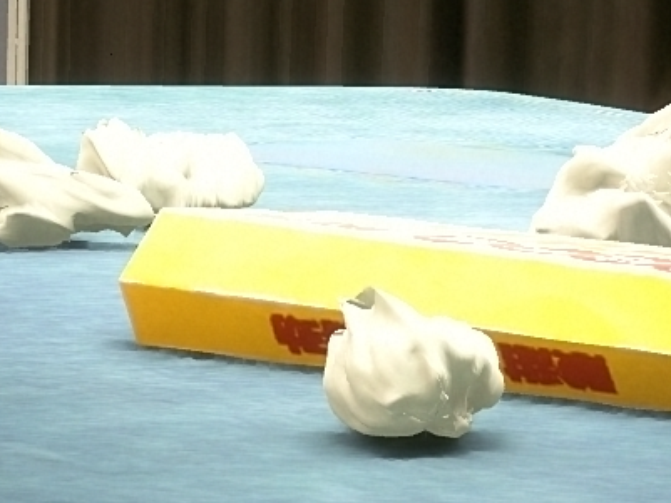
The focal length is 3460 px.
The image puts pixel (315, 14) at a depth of 1.75 m.
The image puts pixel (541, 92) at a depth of 1.71 m.
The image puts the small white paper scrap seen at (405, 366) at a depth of 0.56 m.
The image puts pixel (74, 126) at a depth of 1.24 m.
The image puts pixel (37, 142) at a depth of 1.17 m.
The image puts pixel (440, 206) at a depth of 0.99 m.
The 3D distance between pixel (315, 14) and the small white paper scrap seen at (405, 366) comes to 1.20 m.
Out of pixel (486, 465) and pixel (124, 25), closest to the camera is pixel (486, 465).
